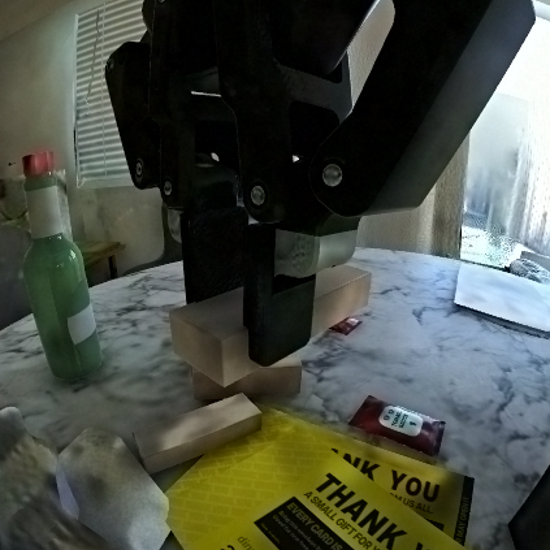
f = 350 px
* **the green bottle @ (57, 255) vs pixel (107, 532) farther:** the green bottle @ (57, 255)
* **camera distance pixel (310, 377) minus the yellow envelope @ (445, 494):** 11 centimetres
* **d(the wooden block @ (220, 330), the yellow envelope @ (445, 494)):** 17 centimetres
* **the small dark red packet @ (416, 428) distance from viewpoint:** 20 centimetres
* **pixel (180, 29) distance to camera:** 7 centimetres
